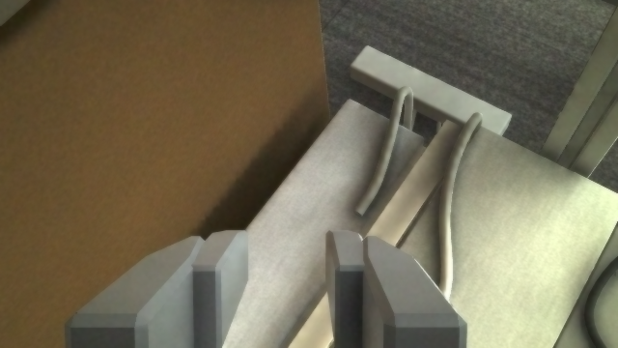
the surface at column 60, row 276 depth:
35.2 cm.
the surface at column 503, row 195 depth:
43.0 cm.
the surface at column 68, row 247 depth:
34.5 cm.
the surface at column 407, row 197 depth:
43.5 cm.
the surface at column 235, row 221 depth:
53.0 cm.
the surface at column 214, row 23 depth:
35.7 cm.
